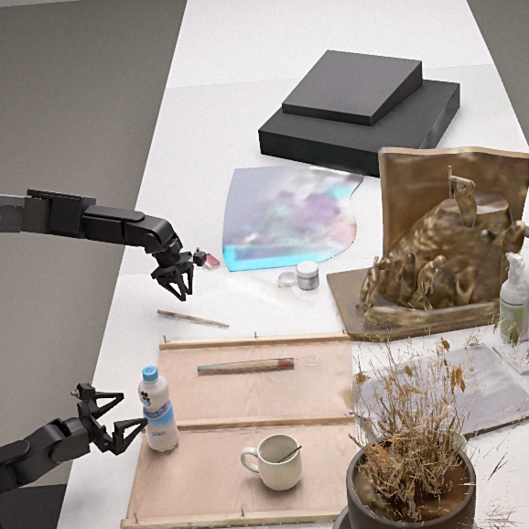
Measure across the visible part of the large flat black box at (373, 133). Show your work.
Actual span: about 62.5 cm
Edge pixels: (265, 154), (452, 118)
Span in the image = sqrt((452 - 265)^2 + (154 - 118)^2) = 190 px
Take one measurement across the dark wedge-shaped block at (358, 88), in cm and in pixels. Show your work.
Actual span: about 37.1 cm
Edge pixels: (299, 82), (410, 95)
Span in the image = sqrt((410 - 299)^2 + (95 - 82)^2) = 112 px
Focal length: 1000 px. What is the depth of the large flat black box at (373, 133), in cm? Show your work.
Distance = focal length * actual span / span in the image = 1000 * 62.5 / 190 = 328.9 cm
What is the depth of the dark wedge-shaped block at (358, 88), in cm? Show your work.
Distance = focal length * actual span / span in the image = 1000 * 37.1 / 112 = 331.2 cm
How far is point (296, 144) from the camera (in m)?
3.15
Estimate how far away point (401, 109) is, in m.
3.25
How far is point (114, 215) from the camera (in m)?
2.43
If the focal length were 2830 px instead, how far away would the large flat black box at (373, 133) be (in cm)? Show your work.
Distance = focal length * actual span / span in the image = 2830 * 62.5 / 190 = 930.9 cm
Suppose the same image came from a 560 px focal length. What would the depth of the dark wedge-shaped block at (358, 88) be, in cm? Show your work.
Distance = focal length * actual span / span in the image = 560 * 37.1 / 112 = 185.5 cm
